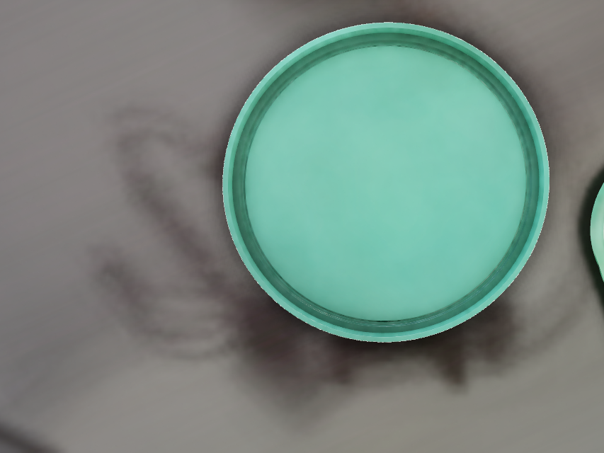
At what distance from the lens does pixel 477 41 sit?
217mm

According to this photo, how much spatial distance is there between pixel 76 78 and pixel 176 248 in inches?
2.11

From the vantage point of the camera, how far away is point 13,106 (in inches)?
8.66

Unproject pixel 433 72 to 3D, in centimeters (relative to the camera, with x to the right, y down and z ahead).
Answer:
(3.6, -4.2, 21.5)

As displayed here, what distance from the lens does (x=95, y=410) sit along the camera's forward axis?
22.6 cm

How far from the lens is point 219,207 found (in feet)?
0.726

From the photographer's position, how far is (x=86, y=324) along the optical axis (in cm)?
22.4

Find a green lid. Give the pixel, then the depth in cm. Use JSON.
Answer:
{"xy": [410, 199], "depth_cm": 21.8}

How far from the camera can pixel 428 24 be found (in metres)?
0.217

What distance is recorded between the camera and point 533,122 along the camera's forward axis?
0.696ft

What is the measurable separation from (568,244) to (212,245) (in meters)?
0.099

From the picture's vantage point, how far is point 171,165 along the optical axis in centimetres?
22.1

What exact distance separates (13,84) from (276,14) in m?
0.074

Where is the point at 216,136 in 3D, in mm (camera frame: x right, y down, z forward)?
(-23, -25, 220)

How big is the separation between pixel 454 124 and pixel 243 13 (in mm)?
65
